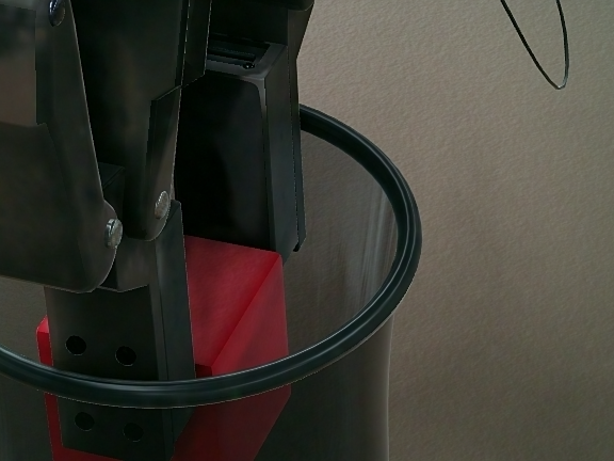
Now determine: pixel 555,256 or pixel 206,31, which is farther from the camera? Pixel 555,256.
Between pixel 499,24 and pixel 514,428, how far is it in millimeters? 153 mm.
Range to pixel 342,112 in millimeters? 722 mm.
What's the range from the camera to pixel 302,19 in millimeters? 537 mm.
Between pixel 555,256 and pixel 342,112, what's the distance in millimeters? 75 mm.
Could you estimate how far pixel 280,90 is from the camera in millimeters? 533 mm.
Of pixel 499,24 and pixel 514,428, which is a longer way from the camera? Pixel 499,24.
I'd like to know the distance between pixel 206,31 and pixel 302,19. Report lengths in millimeters. 68 mm.
